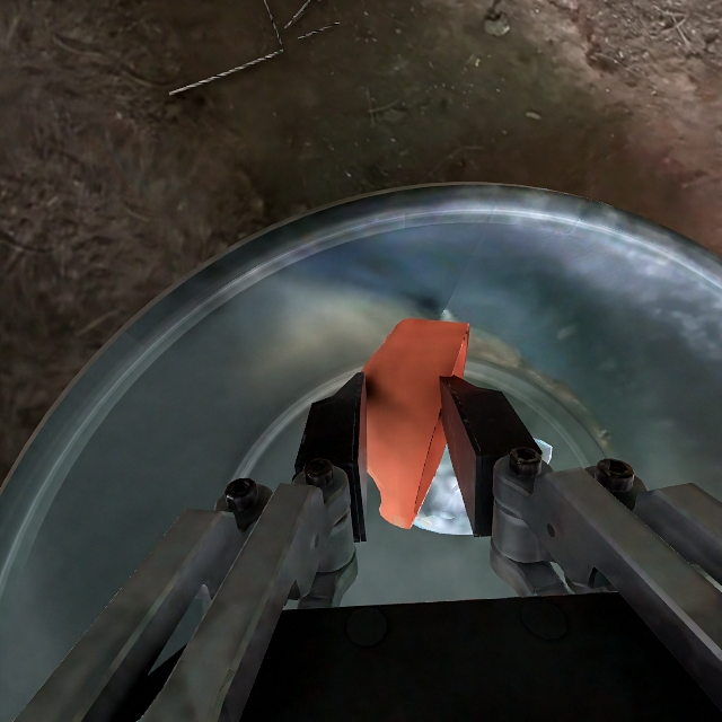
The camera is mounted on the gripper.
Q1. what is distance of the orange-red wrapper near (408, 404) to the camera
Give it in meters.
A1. 0.125 m

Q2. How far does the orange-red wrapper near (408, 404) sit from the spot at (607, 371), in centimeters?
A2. 19.1 cm

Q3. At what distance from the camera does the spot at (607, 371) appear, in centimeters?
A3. 25.5 cm

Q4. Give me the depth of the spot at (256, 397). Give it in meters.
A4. 0.238 m

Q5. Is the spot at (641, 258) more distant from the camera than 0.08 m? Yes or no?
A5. Yes

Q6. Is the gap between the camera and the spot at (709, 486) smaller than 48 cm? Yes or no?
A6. Yes

